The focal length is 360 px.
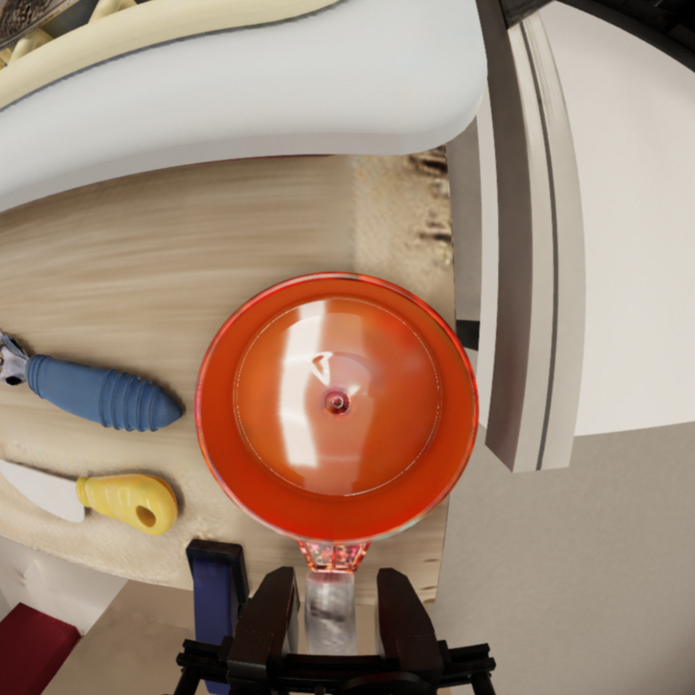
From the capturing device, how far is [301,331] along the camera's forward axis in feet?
0.426

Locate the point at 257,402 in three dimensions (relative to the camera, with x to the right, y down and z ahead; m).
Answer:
(-0.034, 0.020, 0.132)

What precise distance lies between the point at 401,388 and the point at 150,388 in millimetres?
97

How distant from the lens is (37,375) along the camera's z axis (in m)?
0.118

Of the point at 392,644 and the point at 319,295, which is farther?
the point at 319,295

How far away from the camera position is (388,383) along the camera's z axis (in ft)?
0.433

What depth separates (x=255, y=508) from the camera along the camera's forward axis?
113mm

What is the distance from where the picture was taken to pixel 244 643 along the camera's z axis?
0.259ft

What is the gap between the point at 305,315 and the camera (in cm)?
12.9

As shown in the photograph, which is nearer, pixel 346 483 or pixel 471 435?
pixel 471 435

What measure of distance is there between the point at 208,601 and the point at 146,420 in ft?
0.274

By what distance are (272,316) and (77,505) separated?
14.0 cm

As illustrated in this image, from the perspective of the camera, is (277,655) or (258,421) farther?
(258,421)

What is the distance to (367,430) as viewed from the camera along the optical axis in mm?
134

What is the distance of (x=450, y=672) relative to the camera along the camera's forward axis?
0.244ft

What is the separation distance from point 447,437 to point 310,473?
0.054 m

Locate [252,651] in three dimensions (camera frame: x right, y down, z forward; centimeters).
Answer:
(-2.7, 8.7, 7.6)

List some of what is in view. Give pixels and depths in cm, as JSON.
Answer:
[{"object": "blue fork", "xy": [111, 409], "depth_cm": 11.9}, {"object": "orange container", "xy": [318, 369], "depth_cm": 13.2}, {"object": "yellow-handled knife", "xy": [153, 493], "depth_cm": 12.4}]
